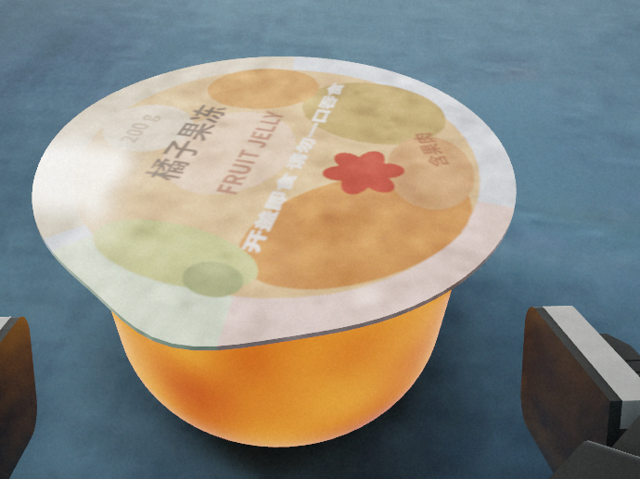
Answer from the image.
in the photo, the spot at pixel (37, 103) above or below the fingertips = above
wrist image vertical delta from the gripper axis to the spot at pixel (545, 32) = 47 millimetres up
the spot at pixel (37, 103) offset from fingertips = 83 millimetres to the left, then 25 millimetres up, then 151 millimetres forward
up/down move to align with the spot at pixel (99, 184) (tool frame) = 28 millimetres up
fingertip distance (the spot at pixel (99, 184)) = 44 millimetres
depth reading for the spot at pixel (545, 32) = 333 millimetres
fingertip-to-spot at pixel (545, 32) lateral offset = 106 millimetres to the right
